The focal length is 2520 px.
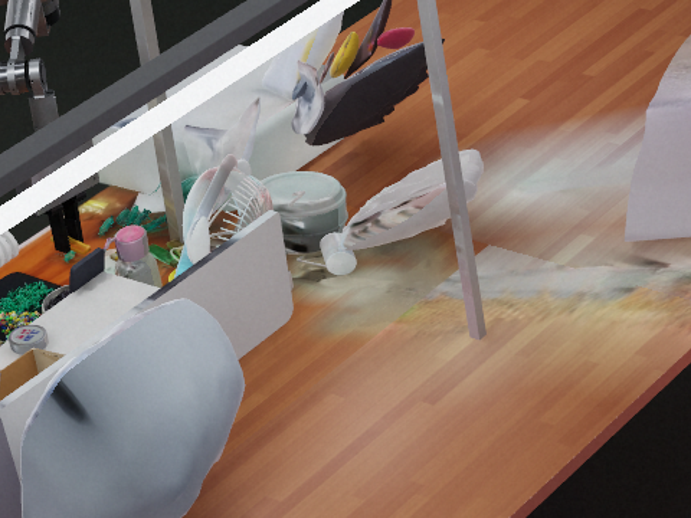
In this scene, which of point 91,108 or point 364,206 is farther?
point 364,206

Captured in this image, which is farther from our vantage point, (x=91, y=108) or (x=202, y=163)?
(x=202, y=163)

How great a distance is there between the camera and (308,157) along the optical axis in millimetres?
4535

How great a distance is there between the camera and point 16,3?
4112 mm

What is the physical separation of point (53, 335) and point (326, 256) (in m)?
0.52

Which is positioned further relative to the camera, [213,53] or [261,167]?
[261,167]

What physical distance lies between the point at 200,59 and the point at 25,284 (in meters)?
1.18

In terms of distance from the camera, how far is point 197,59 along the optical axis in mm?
3171

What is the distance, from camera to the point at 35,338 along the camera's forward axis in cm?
386.7

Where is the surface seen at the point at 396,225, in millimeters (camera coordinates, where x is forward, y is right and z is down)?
(4096, 83, -55)

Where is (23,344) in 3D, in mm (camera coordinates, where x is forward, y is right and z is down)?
(3857, -492, 131)

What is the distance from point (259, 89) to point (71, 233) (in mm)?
550

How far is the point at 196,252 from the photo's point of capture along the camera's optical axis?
3915mm

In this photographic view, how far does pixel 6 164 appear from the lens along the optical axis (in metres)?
2.96

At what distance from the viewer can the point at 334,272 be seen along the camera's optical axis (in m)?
4.18

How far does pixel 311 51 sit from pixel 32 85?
63.9 centimetres

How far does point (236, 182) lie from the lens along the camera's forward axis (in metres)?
4.09
